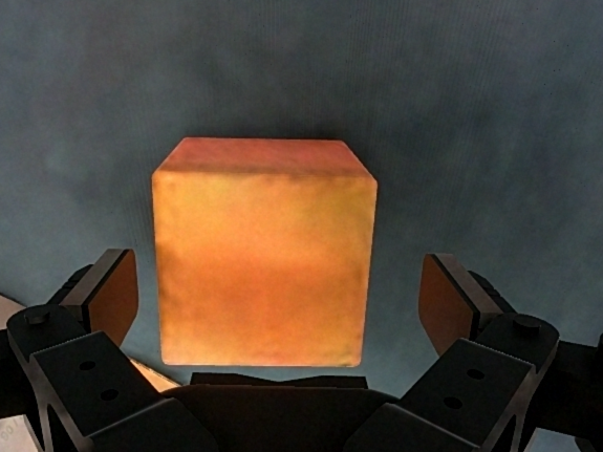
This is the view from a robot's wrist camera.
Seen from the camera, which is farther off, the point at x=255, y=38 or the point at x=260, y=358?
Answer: the point at x=255, y=38
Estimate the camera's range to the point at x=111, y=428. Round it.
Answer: 6 cm
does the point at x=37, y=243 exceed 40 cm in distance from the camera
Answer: nope
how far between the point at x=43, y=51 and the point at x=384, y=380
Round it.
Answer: 22 cm
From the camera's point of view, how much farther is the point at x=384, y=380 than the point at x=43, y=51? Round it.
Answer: 6 cm
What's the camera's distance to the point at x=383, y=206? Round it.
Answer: 22 cm
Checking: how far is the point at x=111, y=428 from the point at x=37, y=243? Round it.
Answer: 18 cm
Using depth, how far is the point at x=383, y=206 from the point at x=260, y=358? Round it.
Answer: 9 cm
